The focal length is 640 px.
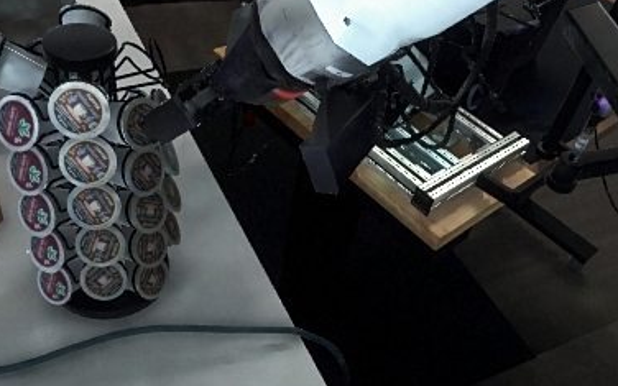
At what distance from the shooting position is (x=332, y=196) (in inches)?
49.38

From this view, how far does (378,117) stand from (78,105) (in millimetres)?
268

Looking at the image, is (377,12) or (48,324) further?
(48,324)

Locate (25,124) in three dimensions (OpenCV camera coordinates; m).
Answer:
(-0.251, -0.061, 0.579)

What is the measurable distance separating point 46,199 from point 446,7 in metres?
0.464

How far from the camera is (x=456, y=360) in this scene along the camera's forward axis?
5.982ft

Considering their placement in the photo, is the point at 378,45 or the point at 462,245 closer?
the point at 378,45

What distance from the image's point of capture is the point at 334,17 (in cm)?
38.3

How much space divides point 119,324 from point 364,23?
0.542 meters

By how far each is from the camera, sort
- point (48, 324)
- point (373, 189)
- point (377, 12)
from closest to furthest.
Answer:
point (377, 12) < point (48, 324) < point (373, 189)

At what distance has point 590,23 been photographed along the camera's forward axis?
579mm

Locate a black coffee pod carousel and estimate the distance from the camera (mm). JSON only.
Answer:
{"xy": [79, 38], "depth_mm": 598}

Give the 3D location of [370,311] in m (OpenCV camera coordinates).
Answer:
(0.188, 0.359, 1.911)

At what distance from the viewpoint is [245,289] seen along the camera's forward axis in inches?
33.07

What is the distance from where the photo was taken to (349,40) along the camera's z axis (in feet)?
1.279

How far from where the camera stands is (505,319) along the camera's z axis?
195.8cm

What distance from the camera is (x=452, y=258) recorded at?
211.7 cm

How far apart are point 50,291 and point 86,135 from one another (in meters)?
0.263
